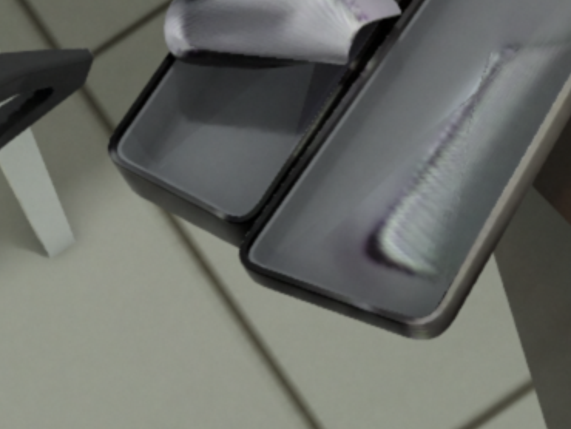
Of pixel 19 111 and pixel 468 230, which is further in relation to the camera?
pixel 468 230

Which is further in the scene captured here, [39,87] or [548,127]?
[548,127]

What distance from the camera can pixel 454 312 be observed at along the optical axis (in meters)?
0.588

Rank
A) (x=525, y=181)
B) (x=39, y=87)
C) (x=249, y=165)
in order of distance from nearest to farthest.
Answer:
(x=39, y=87) < (x=525, y=181) < (x=249, y=165)

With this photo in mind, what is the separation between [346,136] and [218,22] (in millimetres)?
56

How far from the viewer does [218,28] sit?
62.9 centimetres

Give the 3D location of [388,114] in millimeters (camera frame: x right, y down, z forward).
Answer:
(33, -32, 630)

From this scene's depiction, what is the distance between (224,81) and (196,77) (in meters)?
0.010

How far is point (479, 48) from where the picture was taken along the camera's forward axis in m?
0.632

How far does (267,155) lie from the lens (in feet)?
2.122

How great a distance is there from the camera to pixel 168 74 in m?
0.644

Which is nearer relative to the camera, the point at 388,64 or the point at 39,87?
the point at 39,87

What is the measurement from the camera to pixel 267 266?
0.615m

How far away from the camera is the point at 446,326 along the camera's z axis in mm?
588

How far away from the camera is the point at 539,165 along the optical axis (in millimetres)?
604

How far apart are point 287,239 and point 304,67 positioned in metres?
0.071

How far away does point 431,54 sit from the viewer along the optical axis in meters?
0.636

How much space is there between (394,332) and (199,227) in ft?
0.272

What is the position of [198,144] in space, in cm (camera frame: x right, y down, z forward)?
(-3.0, -2.4, 65.5)

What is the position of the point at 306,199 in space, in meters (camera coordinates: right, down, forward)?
(0.007, -0.005, 0.621)

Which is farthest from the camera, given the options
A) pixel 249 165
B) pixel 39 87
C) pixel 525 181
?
pixel 249 165

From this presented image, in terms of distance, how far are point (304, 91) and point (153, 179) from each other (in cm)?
6.5

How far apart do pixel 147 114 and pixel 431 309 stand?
120 millimetres
